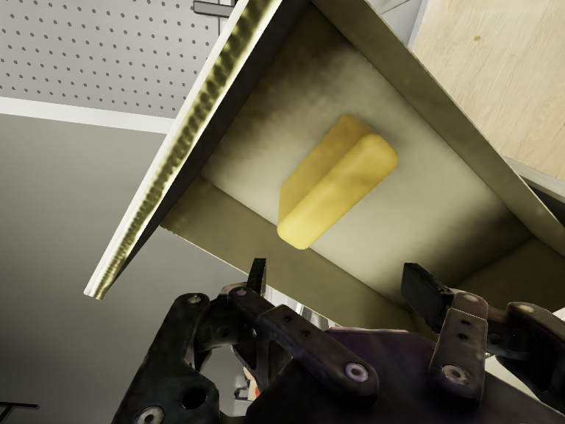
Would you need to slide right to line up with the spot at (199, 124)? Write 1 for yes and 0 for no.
0
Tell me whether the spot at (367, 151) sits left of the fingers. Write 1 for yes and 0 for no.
0
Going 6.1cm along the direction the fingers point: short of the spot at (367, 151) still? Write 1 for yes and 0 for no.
1
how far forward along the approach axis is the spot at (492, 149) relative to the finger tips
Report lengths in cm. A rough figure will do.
13cm
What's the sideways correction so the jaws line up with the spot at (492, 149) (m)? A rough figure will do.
0.20m to the right
